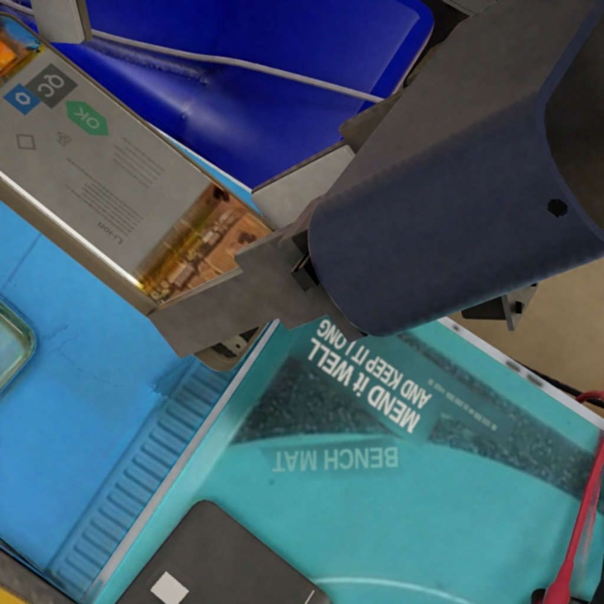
How far back from the lens is the white square near (167, 590)? Use centimeters. Number only.

69.9

Distance between the light grey cable near (311, 82) and the red lead plug near (554, 590) please
Use centimeters. Number only.

40.4

What distance is the point at (120, 209) from the camera at? Use centimeters. Number only.

56.0

what depth is the light grey cable near (311, 82) at
Use centimeters. Number only.

98.6

The white square near (167, 590) and the point at (246, 220): distance? Use centimeters. Number only.

19.3

Nearer to camera: the red lead plug near (554, 590), or the point at (453, 272)?

point at (453, 272)

